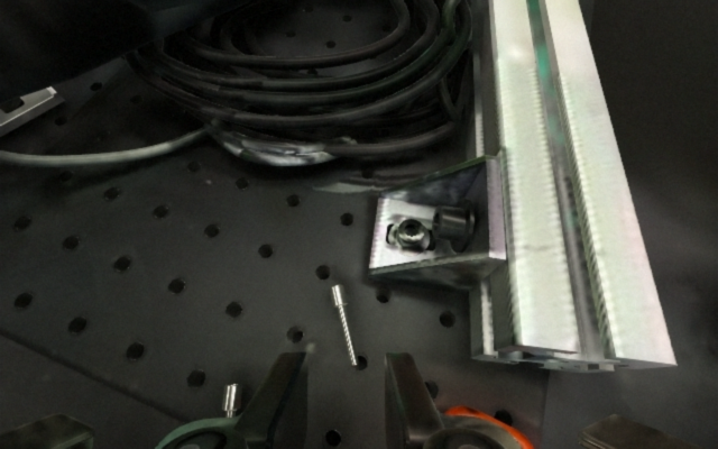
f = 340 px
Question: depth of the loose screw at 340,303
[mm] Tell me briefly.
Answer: About 123 mm.

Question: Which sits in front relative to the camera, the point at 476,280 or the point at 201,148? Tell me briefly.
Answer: That's the point at 476,280.

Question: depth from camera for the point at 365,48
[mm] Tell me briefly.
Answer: 148 mm or so.

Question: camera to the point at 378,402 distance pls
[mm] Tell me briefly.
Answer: It's roughly 114 mm from the lens.

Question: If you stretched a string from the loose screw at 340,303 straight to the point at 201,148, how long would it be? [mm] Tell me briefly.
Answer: They're about 101 mm apart.

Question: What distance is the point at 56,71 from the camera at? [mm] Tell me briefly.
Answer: Looks like 130 mm.

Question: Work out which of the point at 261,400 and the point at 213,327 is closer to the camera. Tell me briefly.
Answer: Looks like the point at 261,400.

